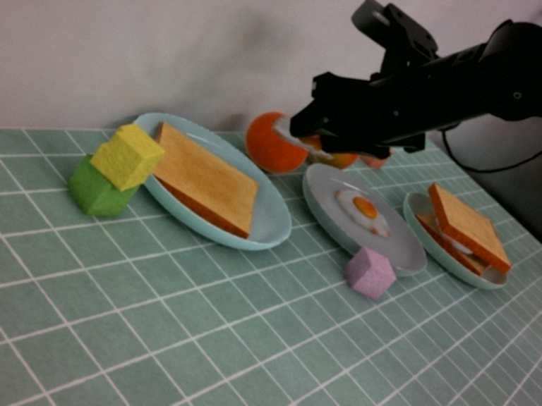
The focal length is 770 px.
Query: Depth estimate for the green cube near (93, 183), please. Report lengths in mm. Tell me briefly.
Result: Close to 584 millimetres.
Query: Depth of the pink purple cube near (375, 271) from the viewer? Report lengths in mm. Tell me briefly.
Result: Estimated at 774 millimetres.
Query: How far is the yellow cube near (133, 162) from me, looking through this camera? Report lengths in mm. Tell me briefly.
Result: 568 millimetres from the camera.
